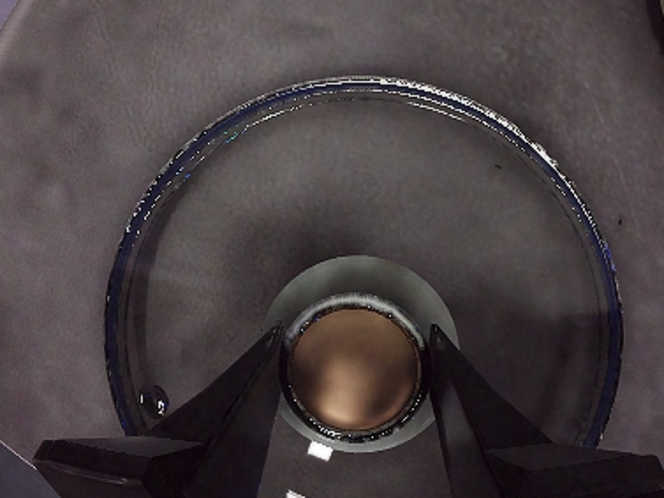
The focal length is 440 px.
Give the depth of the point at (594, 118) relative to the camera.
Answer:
About 19.7 centimetres.
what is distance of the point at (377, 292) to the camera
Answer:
About 15.0 centimetres.
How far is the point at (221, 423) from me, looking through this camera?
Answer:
About 9.3 centimetres.
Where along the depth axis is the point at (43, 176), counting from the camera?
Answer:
About 22.6 centimetres.
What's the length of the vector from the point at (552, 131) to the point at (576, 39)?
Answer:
About 6.5 centimetres.
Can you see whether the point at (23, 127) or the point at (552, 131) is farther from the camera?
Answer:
The point at (23, 127).
